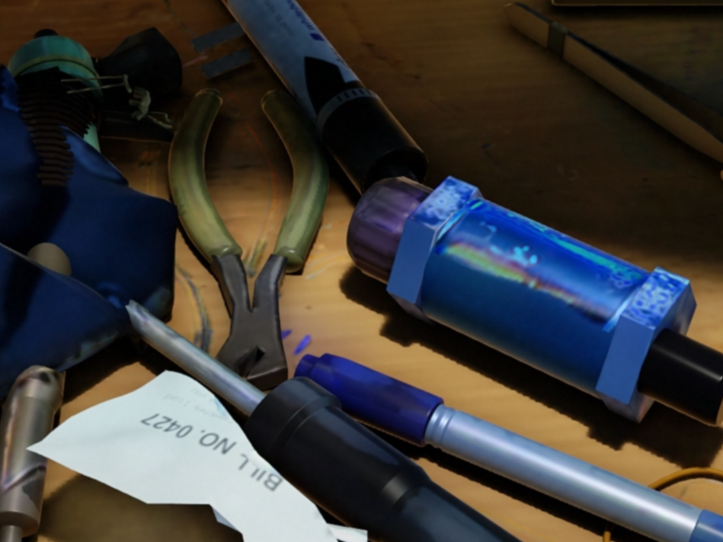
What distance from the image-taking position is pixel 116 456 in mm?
326

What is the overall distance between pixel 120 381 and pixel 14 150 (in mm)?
68

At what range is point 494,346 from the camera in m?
0.37

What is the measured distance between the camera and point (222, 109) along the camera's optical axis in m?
0.46

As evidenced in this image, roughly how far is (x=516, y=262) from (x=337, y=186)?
8.5cm

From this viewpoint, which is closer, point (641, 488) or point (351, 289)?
point (641, 488)

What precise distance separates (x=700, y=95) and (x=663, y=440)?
138mm

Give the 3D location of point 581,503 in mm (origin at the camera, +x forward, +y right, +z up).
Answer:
(341, 50, -53)

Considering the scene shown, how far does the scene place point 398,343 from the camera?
15.24 inches

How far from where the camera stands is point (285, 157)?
439 millimetres

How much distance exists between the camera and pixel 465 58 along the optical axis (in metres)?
0.47

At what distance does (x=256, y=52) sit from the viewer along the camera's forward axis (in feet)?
1.56

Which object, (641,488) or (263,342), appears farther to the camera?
(263,342)

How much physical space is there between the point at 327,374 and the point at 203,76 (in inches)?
5.52

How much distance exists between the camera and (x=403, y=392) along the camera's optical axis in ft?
1.18

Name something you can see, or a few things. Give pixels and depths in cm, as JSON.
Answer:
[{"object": "green handled cutters", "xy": [266, 336], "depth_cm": 38.0}, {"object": "blue cylinder", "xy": [528, 271], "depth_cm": 35.9}, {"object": "torn white paper", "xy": [174, 447], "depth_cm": 33.0}, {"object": "dark blue cloth", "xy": [116, 266], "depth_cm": 38.2}, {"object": "black soldering iron", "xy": [366, 477], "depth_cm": 33.0}]

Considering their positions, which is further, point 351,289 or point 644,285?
point 351,289

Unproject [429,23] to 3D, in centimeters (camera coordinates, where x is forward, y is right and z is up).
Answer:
(48.7, 2.2, 8.0)
